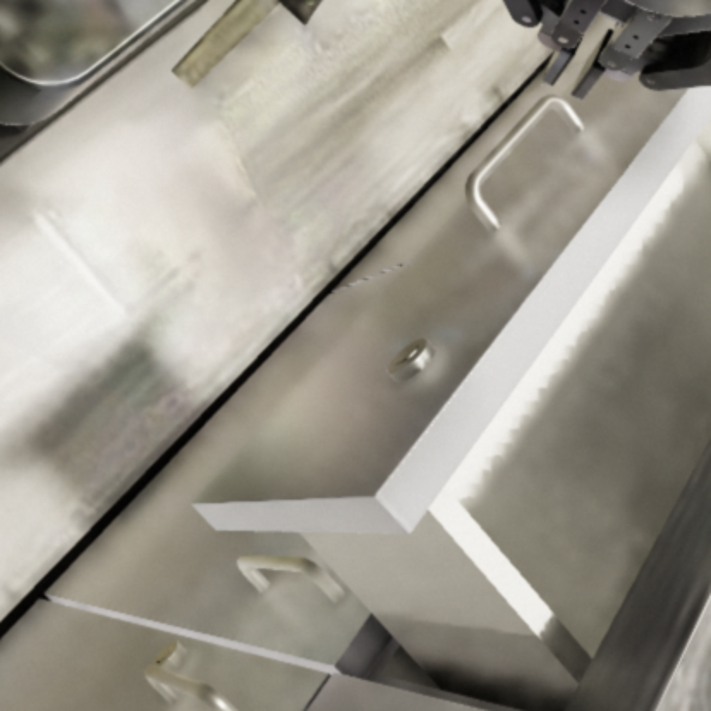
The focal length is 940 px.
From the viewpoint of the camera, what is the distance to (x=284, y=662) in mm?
532

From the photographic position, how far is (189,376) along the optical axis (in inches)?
44.15

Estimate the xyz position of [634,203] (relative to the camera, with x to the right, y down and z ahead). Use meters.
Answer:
(0.125, -0.068, 0.414)

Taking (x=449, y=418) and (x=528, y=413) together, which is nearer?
(x=449, y=418)

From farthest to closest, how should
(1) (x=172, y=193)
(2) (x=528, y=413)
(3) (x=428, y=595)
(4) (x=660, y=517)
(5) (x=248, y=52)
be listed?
(5) (x=248, y=52)
(1) (x=172, y=193)
(4) (x=660, y=517)
(2) (x=528, y=413)
(3) (x=428, y=595)

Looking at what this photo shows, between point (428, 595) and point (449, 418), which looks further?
point (428, 595)

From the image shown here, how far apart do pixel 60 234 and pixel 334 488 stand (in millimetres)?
805

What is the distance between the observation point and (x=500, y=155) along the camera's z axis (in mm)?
488

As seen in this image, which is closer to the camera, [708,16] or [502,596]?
[708,16]

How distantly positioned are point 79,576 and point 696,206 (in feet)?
2.21

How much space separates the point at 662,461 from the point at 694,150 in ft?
0.77

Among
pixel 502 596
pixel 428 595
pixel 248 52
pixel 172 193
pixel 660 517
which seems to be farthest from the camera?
pixel 248 52

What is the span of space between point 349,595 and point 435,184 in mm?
878

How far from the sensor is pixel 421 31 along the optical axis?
1388 millimetres

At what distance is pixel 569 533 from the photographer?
554 mm

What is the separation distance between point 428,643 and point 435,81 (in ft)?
3.53

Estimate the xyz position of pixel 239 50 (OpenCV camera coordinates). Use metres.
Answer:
(-0.155, -0.408, 1.217)

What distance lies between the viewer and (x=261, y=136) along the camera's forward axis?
1.22m

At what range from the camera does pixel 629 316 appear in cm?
60.9

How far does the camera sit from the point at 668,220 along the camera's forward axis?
646mm

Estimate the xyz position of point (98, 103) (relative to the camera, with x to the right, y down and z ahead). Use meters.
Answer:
(-0.310, -0.304, 1.105)

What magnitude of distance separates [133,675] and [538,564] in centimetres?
29.8

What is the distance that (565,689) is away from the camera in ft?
1.33
